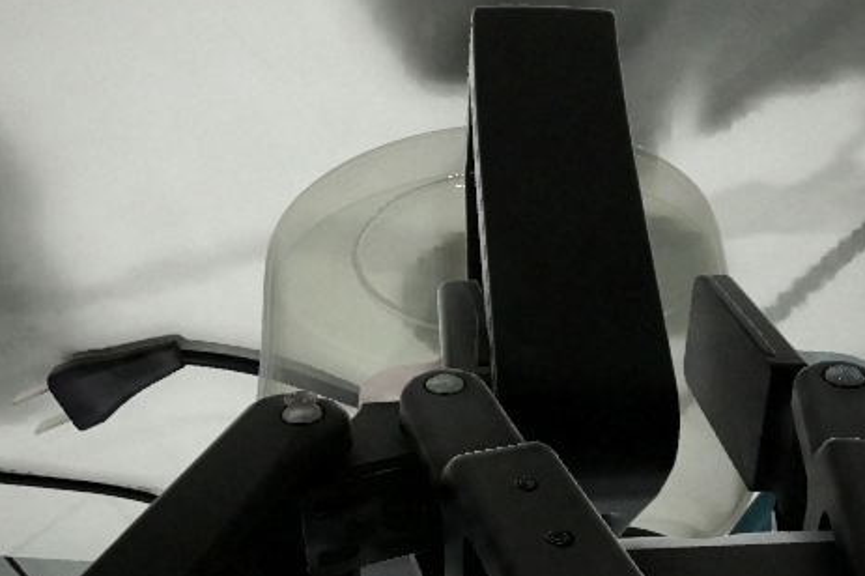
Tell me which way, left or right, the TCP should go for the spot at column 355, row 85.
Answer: left
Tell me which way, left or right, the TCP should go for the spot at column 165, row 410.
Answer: left
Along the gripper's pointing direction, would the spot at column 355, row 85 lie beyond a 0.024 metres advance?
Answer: yes
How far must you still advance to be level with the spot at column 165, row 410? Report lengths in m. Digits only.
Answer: 0.153
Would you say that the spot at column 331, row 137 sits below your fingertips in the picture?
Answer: no
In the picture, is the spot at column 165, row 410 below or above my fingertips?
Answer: below
